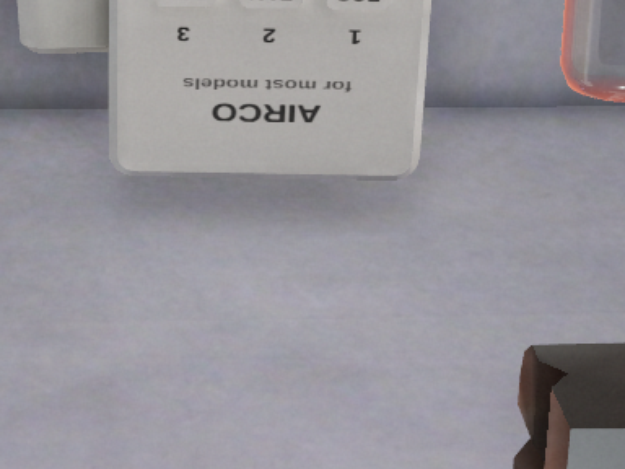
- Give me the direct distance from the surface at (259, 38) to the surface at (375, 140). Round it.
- Around 2 centimetres.
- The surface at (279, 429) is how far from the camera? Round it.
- Around 22 centimetres.
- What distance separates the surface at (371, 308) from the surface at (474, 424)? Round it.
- Around 3 centimetres.
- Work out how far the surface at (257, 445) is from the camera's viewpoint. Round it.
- Around 22 centimetres.
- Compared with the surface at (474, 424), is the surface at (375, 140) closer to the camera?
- No.
